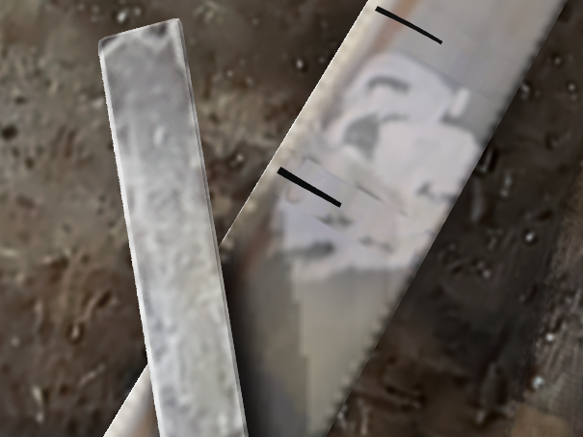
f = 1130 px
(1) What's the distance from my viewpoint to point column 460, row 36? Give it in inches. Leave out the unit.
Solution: 12.0
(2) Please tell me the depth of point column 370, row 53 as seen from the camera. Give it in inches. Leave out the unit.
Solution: 11.8
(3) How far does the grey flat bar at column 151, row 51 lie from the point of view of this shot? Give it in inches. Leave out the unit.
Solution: 11.2
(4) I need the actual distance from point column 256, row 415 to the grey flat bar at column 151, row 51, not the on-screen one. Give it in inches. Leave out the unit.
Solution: 3.7
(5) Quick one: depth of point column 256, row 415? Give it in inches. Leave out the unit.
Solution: 10.9
